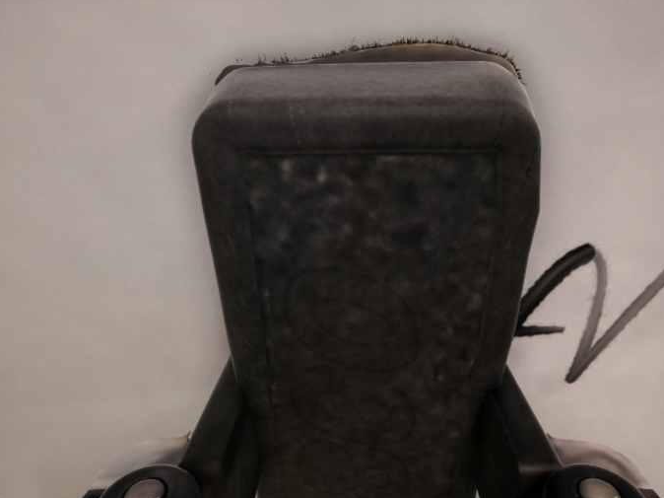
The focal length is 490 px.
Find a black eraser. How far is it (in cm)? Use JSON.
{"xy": [395, 229], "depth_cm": 6.9}
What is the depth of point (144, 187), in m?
0.092
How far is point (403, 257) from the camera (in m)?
0.071
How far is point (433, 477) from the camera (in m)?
0.099
